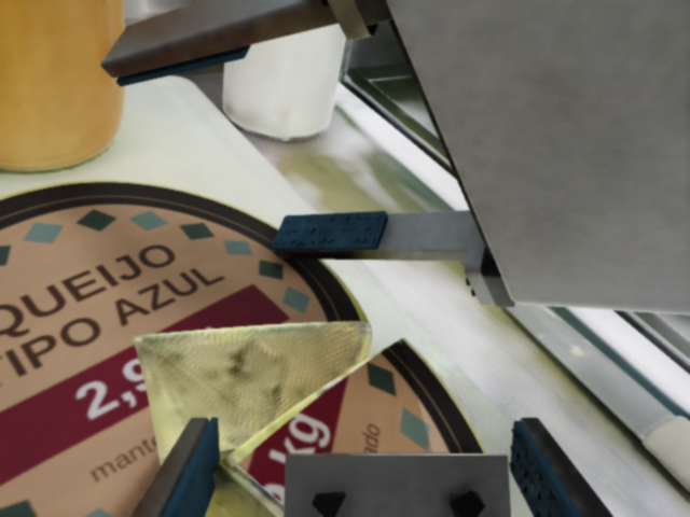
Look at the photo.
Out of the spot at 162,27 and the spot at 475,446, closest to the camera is the spot at 162,27.
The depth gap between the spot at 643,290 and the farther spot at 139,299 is 4.2 centimeters.
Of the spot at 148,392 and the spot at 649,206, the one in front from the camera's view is the spot at 649,206.
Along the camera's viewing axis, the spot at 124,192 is 26.2 centimeters out.
